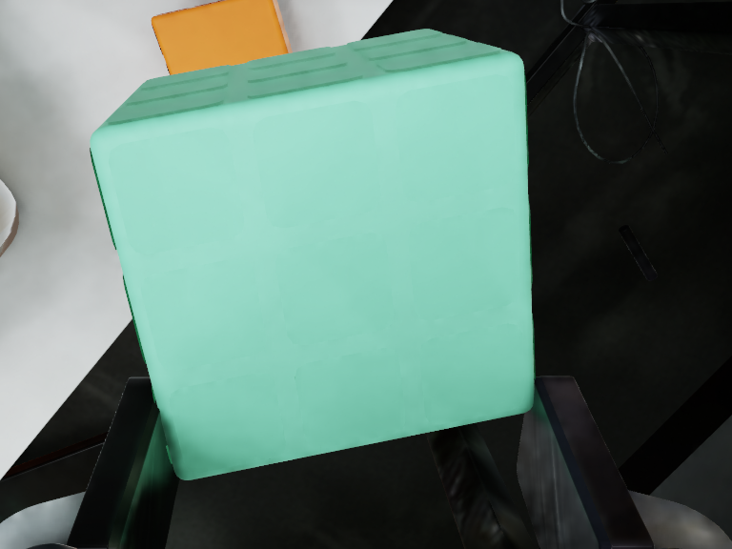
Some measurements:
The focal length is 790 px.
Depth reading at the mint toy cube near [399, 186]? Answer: about 4.3 inches
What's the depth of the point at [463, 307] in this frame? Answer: about 4.7 inches
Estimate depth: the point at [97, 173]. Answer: about 4.1 inches
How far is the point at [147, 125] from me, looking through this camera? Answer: about 4.0 inches
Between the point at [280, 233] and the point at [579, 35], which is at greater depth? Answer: the point at [579, 35]
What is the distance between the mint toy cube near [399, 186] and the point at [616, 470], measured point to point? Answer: about 1.9 inches
